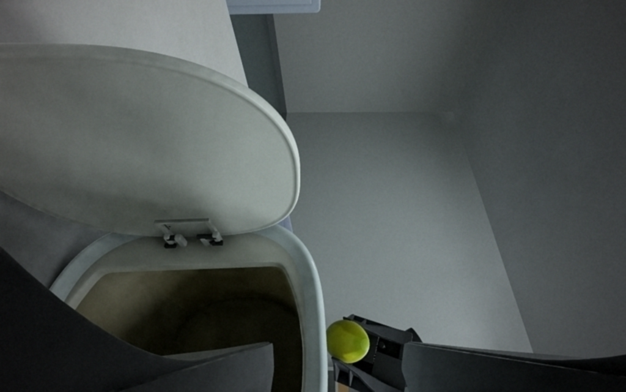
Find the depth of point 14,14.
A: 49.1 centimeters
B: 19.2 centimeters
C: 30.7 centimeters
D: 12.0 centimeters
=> D
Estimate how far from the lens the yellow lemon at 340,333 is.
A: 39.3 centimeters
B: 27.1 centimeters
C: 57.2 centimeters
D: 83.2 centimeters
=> A
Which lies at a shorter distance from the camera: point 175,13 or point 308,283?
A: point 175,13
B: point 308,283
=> B
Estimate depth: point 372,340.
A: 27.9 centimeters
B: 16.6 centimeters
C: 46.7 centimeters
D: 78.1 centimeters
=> C
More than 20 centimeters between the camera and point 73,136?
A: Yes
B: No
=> B
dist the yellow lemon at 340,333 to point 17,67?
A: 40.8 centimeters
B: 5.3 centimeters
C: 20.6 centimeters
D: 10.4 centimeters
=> A
